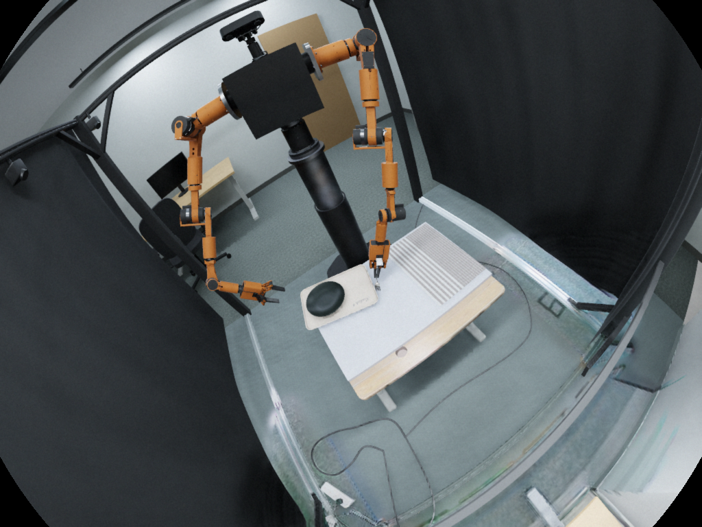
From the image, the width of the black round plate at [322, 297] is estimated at 0.7 feet.
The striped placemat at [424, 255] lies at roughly 4.4 feet from the camera.
